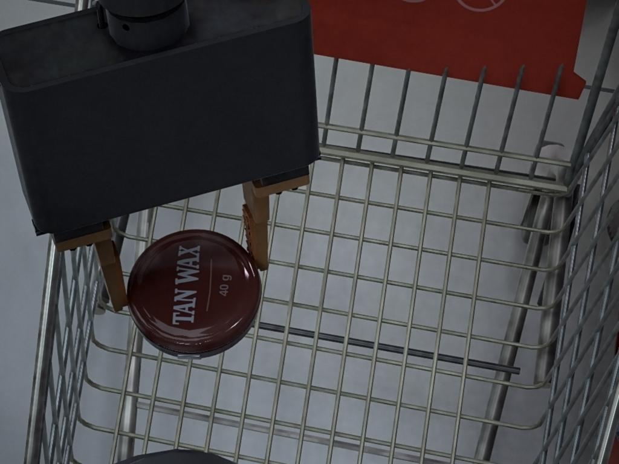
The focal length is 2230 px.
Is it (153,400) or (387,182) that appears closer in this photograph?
(153,400)

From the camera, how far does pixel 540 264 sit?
2.132 metres

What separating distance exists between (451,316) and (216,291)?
102.4 cm

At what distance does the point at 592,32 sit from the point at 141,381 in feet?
1.919

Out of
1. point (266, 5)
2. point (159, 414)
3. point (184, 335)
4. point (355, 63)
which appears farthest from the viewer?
point (355, 63)

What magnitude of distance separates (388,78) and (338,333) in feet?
0.913

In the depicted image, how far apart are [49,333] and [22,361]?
2.652ft

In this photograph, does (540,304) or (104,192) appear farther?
(540,304)

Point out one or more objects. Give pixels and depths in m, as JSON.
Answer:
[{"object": "wire basket trolley", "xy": [546, 45], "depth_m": 1.561}, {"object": "dark red polish tin", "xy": [200, 354], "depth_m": 1.090}]

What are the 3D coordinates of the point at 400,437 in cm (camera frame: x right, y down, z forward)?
(8.3, 18.9, 204.9)

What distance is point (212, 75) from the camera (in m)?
1.005

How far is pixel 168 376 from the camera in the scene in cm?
206.0

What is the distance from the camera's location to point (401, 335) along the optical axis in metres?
2.092

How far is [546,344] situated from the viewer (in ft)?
5.175

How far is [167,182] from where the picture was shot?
1038 mm

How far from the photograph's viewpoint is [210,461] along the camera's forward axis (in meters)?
0.493

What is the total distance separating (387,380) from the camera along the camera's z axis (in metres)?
2.072

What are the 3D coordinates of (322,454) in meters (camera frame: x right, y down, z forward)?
(0.012, 0.203, 2.037)
